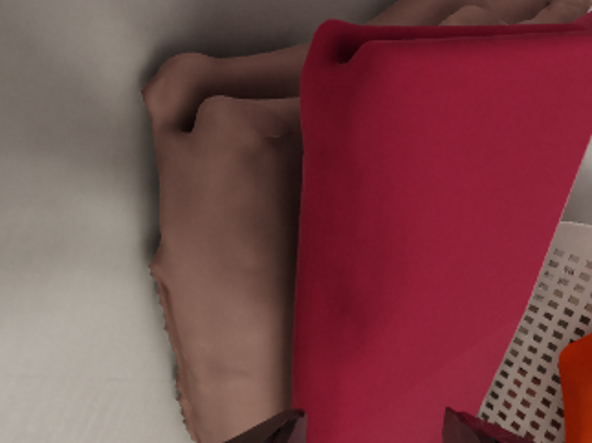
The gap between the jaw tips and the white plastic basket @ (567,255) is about 13.7 in.
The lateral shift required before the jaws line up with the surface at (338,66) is 0.3 in left.
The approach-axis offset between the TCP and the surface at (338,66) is 1.0 in.
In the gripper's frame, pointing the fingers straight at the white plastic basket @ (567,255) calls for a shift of 6.7 in right and 5.2 in down.
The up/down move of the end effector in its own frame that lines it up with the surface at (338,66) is 2.7 in up.
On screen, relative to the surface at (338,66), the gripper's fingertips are lower.
